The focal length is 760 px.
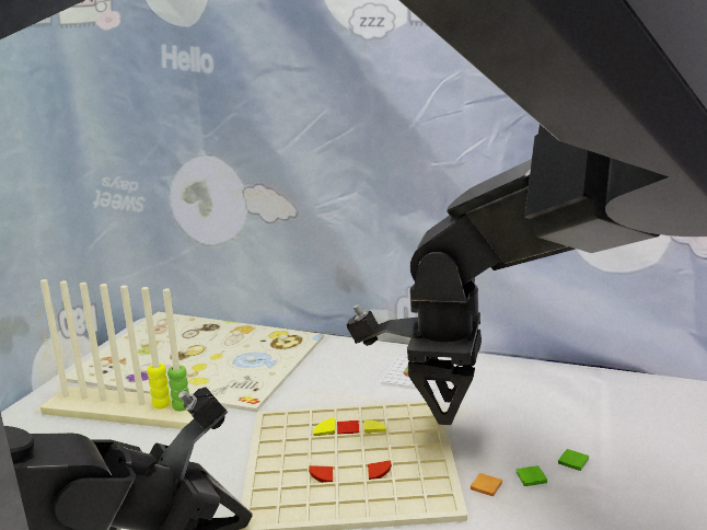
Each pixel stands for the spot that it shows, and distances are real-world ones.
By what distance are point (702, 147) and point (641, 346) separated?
596 millimetres

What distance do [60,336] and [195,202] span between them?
0.272 metres

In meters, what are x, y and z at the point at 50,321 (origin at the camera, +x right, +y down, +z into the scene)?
(-0.376, 0.070, 0.955)

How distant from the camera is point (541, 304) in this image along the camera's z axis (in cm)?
99.9

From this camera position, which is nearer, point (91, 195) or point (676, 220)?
point (676, 220)

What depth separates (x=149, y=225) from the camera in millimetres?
1196

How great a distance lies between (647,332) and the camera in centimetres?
97.1

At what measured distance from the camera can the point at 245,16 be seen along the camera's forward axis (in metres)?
0.980

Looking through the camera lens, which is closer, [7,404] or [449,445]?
[449,445]

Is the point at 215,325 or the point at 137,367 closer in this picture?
the point at 137,367

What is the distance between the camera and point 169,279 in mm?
1239

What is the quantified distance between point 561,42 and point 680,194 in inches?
7.56

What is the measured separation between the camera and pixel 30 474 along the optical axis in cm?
58.0

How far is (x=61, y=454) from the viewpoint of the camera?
1.995ft

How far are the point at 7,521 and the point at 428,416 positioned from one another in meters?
0.631

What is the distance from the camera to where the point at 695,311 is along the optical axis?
3.112 feet

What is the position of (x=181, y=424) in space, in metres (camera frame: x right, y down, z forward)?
(-0.205, 0.189, 0.912)
